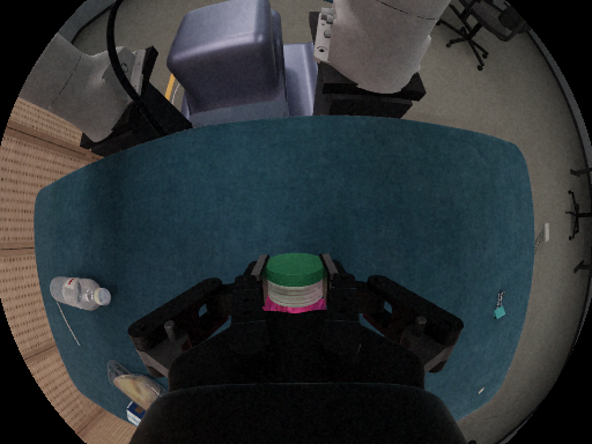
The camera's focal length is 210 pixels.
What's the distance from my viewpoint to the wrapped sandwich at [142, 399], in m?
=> about 0.237 meters
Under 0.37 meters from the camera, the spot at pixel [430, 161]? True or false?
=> true
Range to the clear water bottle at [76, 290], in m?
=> about 0.213 meters
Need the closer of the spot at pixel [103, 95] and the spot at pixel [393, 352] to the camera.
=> the spot at pixel [393, 352]
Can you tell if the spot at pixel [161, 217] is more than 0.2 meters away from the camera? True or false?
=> true
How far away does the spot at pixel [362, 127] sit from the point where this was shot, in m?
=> about 0.273 meters
